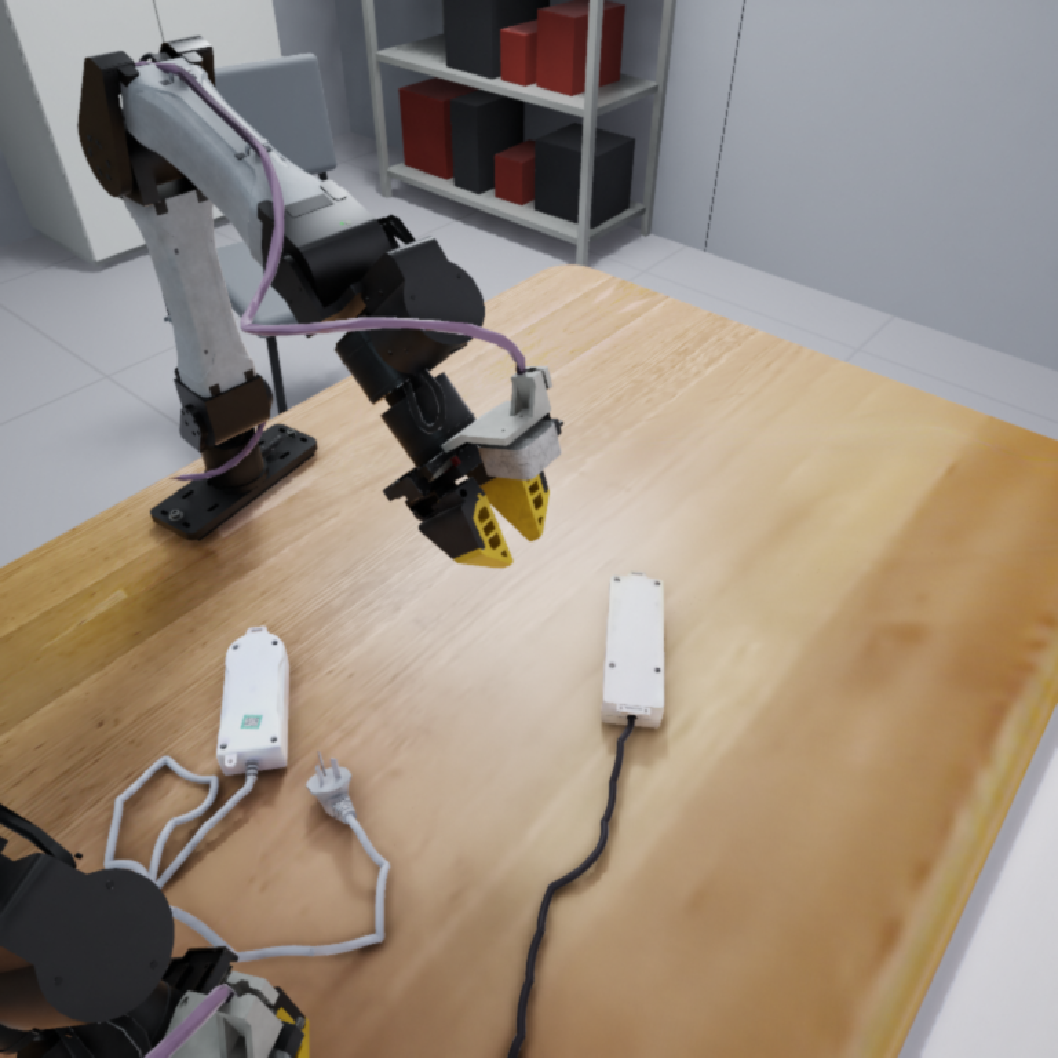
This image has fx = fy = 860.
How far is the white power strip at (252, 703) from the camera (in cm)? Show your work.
Physical size ≈ 5.4 cm
Endpoints: (223, 700), (287, 707)
Apparent size = √((287 - 223)² + (707 - 700)²) = 64 px
Distance from the camera = focal length × physical size / apparent size = 860 × 5.4 / 64 = 72.6 cm
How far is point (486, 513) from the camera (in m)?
0.61
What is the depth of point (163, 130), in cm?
63.7
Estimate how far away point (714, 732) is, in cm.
75.5
